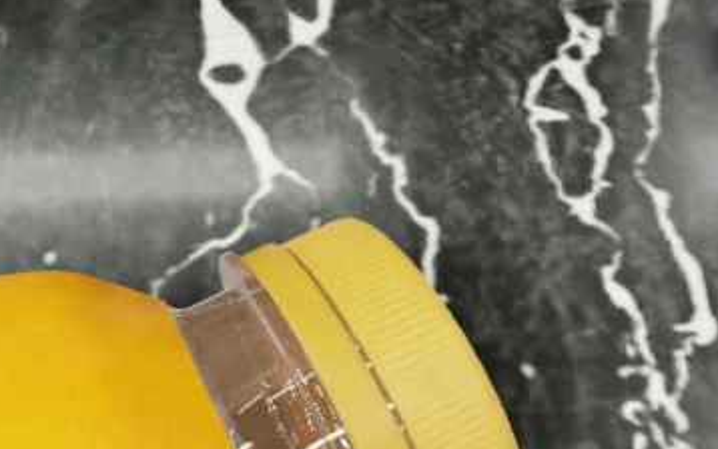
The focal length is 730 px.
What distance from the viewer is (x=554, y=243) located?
11.9 centimetres

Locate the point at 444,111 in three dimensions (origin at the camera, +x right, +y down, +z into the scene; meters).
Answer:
(0.013, -0.019, 0.124)

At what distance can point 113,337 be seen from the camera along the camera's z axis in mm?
68

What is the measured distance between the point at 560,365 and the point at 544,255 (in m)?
0.016

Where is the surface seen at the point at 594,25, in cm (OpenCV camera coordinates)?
(3.8, -3.4, 12.7)

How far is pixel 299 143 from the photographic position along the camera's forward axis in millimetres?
122

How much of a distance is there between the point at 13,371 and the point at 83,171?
0.220 ft

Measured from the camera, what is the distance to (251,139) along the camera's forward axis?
0.401ft

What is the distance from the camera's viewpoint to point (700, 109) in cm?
12.4

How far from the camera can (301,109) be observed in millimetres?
124

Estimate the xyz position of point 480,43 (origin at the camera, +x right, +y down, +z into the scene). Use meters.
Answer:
(0.020, -0.031, 0.126)

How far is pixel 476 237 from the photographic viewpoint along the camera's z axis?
119 millimetres

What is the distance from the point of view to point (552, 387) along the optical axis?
0.376 feet

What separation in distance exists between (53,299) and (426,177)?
0.221 feet

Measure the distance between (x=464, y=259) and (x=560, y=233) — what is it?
0.049 feet

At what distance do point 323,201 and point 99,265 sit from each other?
3.8cm

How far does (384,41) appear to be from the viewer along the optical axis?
12.6 cm
